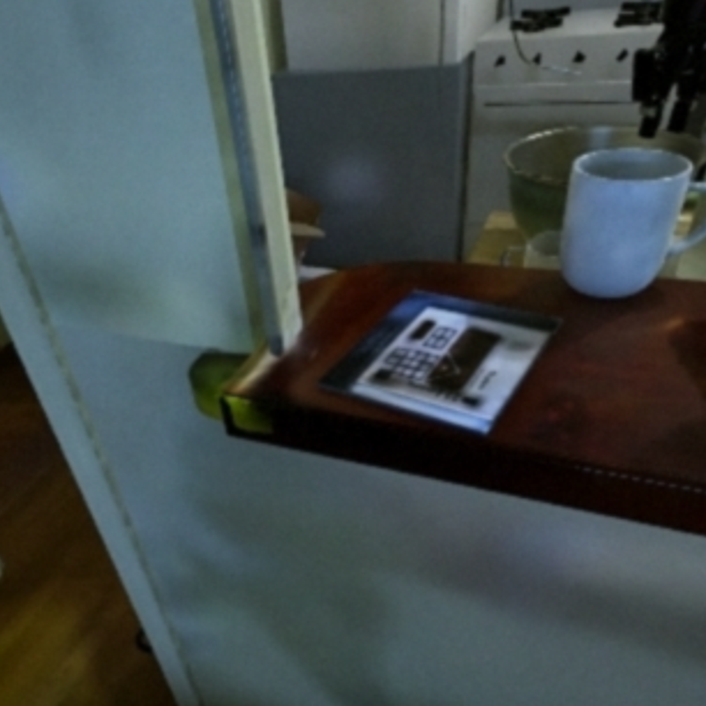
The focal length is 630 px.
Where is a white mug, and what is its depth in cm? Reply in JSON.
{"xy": [603, 188], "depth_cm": 46.7}
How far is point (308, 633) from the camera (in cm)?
78.0
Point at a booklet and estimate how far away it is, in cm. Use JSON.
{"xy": [437, 356], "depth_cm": 48.3}
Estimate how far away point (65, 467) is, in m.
2.156
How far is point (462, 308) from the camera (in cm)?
53.5
